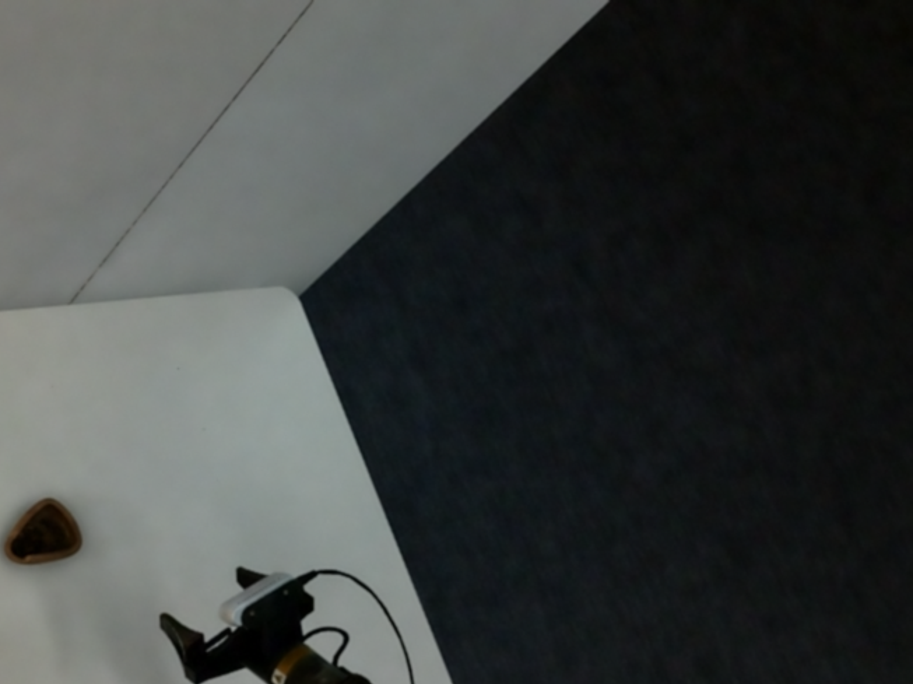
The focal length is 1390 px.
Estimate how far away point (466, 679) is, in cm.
288.4
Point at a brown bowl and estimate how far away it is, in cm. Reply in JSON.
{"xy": [66, 550], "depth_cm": 164.3}
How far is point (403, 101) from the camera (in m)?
1.639
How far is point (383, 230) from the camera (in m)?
3.347
